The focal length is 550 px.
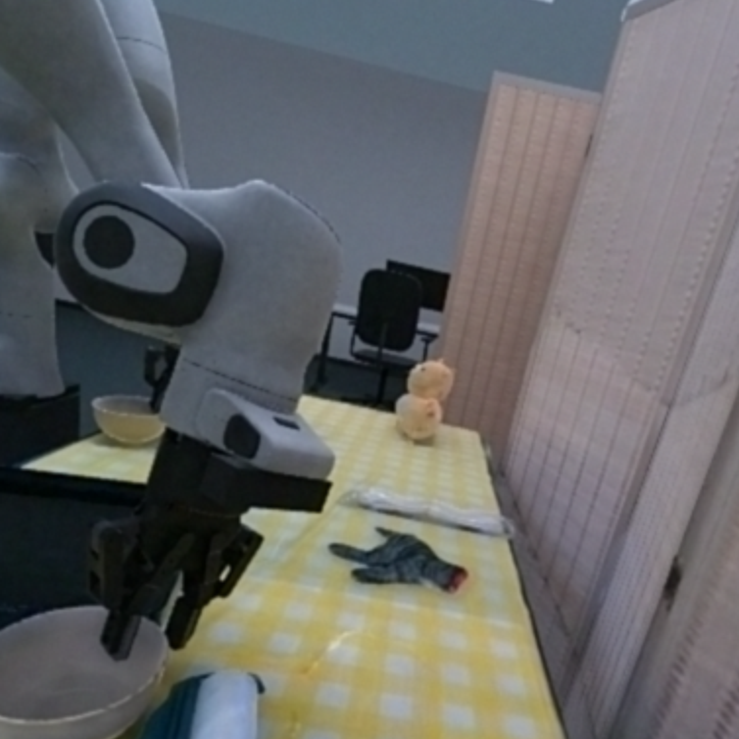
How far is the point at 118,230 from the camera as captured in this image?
14.93 inches

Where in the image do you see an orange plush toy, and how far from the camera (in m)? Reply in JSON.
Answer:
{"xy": [420, 387], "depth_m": 1.258}

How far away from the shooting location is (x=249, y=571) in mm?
608

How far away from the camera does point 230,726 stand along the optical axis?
1.102ft

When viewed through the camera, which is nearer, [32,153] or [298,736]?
[298,736]

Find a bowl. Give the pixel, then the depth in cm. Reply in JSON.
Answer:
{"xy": [24, 665], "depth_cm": 39.4}

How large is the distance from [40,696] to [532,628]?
465mm

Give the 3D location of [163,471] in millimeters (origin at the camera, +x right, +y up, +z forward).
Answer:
(-137, -76, 386)

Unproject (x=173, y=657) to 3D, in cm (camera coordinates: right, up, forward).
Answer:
(-16.5, -25.3, 45.4)

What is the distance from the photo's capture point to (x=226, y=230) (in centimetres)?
39.2

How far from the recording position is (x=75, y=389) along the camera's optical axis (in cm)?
117.8

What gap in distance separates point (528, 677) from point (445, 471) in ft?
2.001

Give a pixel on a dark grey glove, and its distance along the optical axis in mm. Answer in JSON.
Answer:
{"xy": [414, 561], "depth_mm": 652}

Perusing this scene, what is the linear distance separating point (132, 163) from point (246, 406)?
0.841 ft

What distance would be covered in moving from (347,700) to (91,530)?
0.799ft

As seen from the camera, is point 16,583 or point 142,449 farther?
point 142,449

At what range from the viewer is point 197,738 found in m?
0.333

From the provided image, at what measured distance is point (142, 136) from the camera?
51.1 centimetres

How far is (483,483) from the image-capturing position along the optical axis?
1052 millimetres

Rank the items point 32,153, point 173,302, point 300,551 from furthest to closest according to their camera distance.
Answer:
point 32,153
point 300,551
point 173,302
